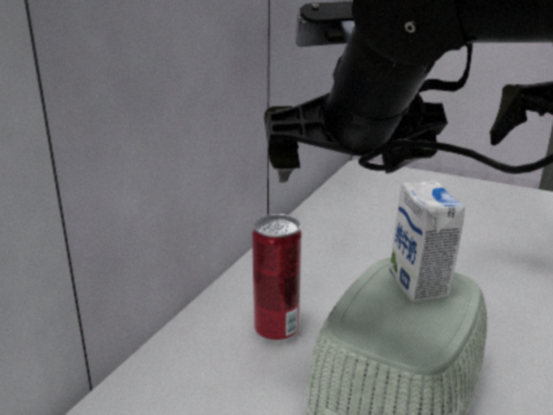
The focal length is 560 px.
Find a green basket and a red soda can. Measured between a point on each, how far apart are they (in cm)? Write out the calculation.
Green basket: pixel (442, 335), depth: about 52.1 cm
Red soda can: pixel (271, 322), depth: about 65.5 cm
Difference in the image plane: about 16.2 cm
Depth difference = 65.5 - 52.1 = 13.4 cm
Distance = sqrt(difference in the image plane^2 + depth difference^2) = sqrt(16.2^2 + 13.4^2) = 21.0 cm
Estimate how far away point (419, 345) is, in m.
0.51
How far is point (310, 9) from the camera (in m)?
0.43
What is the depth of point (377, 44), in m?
0.32
